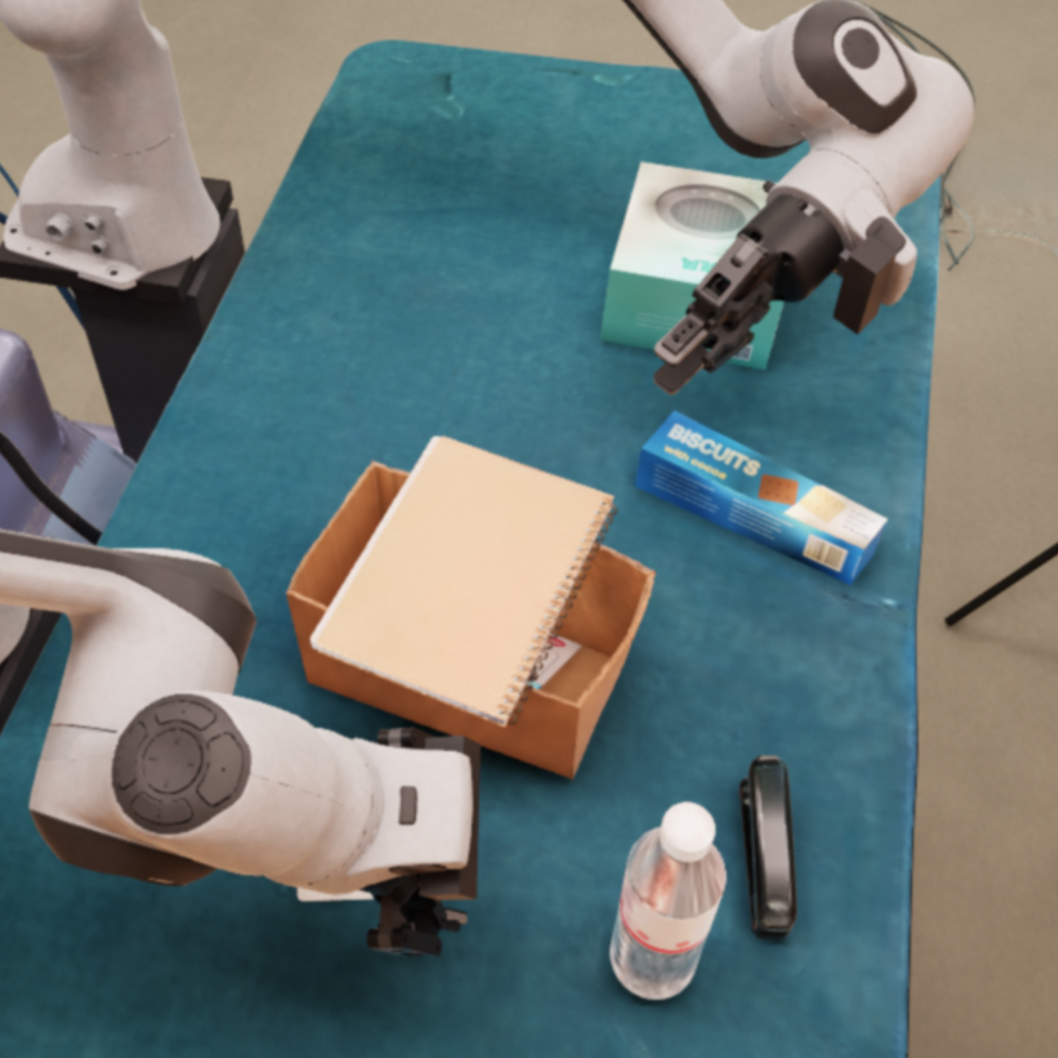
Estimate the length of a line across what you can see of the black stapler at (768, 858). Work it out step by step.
Real size ~ 12.9 cm
Opposite edges: (761, 755), (775, 939)
Size in the image = sqrt((775 - 761)**2 + (939 - 755)**2) = 185 px
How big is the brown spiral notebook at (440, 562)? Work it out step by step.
Real size ~ 15.8 cm
Opposite edges: (375, 531), (560, 619)
Size in the image = sqrt((560 - 375)**2 + (619 - 531)**2) = 205 px
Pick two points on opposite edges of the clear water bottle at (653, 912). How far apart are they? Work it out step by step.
Real size ~ 5.8 cm
Opposite edges: (620, 901), (709, 931)
Size in the image = sqrt((709 - 620)**2 + (931 - 901)**2) = 94 px
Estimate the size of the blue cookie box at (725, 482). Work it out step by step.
Real size ~ 21.6 cm
Opposite edges: (645, 443), (872, 556)
Size in the image = sqrt((872 - 645)**2 + (556 - 443)**2) = 254 px
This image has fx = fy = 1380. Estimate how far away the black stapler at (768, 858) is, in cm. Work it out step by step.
Distance from the camera = focal length * real size / size in the image = 1380 * 12.9 / 185 = 96.2 cm
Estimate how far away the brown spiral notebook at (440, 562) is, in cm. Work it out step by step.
Distance from the camera = focal length * real size / size in the image = 1380 * 15.8 / 205 = 106.4 cm
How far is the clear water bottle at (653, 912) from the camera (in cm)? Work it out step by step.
Distance from the camera = focal length * real size / size in the image = 1380 * 5.8 / 94 = 85.1 cm
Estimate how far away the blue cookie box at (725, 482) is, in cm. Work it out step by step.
Distance from the camera = focal length * real size / size in the image = 1380 * 21.6 / 254 = 117.4 cm
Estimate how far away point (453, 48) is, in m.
1.700
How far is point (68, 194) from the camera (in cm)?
137.1
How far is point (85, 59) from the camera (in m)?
1.201
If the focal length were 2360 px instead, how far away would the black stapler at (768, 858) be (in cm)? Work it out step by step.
Distance from the camera = focal length * real size / size in the image = 2360 * 12.9 / 185 = 164.6 cm
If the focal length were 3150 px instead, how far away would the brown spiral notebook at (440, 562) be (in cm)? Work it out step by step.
Distance from the camera = focal length * real size / size in the image = 3150 * 15.8 / 205 = 242.8 cm
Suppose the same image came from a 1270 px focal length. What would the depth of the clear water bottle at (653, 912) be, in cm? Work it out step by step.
Distance from the camera = focal length * real size / size in the image = 1270 * 5.8 / 94 = 78.4 cm
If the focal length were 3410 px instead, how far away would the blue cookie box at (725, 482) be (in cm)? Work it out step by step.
Distance from the camera = focal length * real size / size in the image = 3410 * 21.6 / 254 = 290.0 cm
